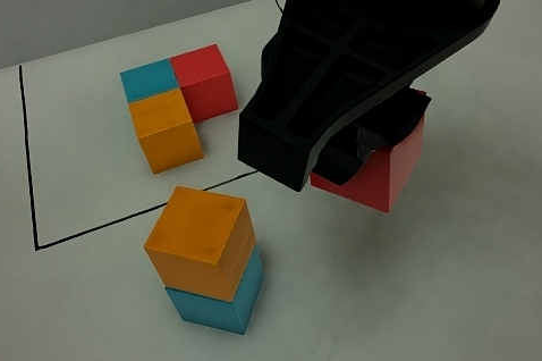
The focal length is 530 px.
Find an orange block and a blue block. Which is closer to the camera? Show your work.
Orange block: at (216, 263), depth ≈ 25.1 cm
Blue block: at (201, 315), depth ≈ 30.4 cm
Depths: 25.1 < 30.4
Closer to the camera: orange block
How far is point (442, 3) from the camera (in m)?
0.149
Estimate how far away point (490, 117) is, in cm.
40.6
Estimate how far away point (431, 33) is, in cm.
15.4
